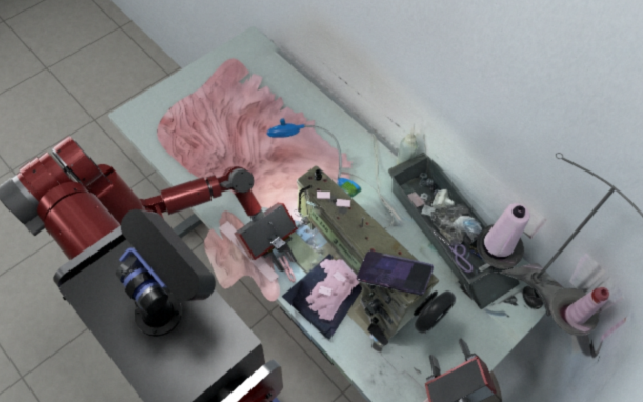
The phone near (419, 273) appears at a camera distance of 1.4 m.
The picture puts the metal thread stand near (535, 296) at a depth of 1.7 m.
The dark grey tray near (489, 290) lies at roughly 1.7 m from the camera.
Of the surface at (22, 383) and the pink thread cone near (601, 294), the camera is farther from the surface at (22, 383).
The sewing machine near (352, 242) appears at a camera distance of 1.5 m.
The camera sees the surface at (553, 157) at a depth of 1.4 m.
Of the surface at (465, 401) and the surface at (178, 16), the camera is farther from the surface at (178, 16).
